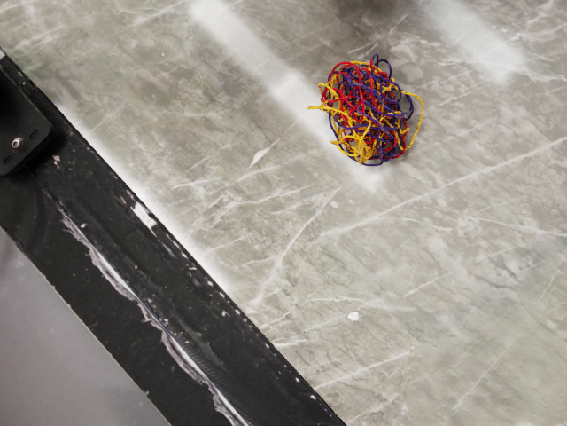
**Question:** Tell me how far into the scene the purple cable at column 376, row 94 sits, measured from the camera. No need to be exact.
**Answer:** Approx. 19 inches.

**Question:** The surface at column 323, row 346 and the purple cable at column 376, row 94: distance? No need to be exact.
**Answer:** Approx. 9 inches.

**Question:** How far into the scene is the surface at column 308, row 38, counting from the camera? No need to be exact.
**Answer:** Approx. 23 inches.

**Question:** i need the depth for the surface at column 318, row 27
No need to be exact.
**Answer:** Approx. 23 inches.

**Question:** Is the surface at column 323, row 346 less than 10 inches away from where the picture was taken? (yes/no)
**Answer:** No.

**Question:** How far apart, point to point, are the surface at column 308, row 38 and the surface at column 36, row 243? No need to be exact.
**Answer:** Approx. 13 inches.

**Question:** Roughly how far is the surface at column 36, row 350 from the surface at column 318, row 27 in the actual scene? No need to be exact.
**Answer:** Approx. 17 inches.

